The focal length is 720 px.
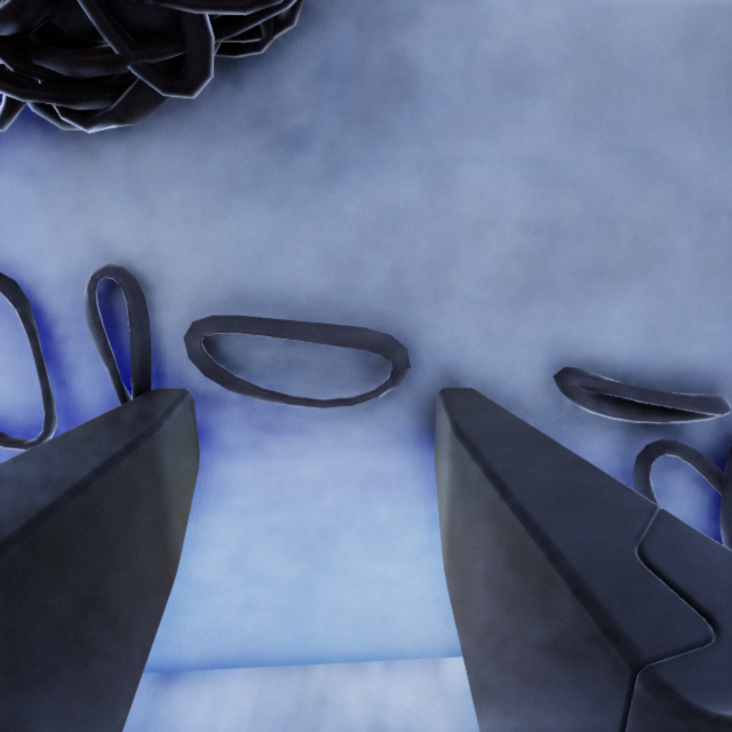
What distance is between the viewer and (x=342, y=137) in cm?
7.5

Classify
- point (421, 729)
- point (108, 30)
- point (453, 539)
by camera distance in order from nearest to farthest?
point (108, 30), point (453, 539), point (421, 729)

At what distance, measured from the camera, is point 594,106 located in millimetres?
73

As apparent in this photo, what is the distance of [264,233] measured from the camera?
0.078m

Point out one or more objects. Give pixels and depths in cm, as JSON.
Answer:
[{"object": "loose bands", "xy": [631, 404], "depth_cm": 8.5}, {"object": "small rubber ring", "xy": [204, 328], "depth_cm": 8.0}]

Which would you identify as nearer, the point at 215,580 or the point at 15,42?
the point at 15,42

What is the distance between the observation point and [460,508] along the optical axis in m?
0.069

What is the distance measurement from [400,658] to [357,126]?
0.236ft

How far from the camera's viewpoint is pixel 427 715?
94mm

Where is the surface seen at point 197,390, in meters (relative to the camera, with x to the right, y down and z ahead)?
(-0.020, 0.003, 0.086)

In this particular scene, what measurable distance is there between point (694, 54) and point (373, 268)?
38 millimetres

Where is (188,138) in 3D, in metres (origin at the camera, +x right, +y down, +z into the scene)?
(-0.018, -0.023, 0.075)

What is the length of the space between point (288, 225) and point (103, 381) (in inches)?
1.15

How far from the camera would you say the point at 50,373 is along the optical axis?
85 mm

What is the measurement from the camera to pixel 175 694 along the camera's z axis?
0.100 m

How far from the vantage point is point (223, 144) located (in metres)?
0.075

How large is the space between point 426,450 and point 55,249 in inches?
1.90

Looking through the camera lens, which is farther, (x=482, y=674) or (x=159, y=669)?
(x=159, y=669)
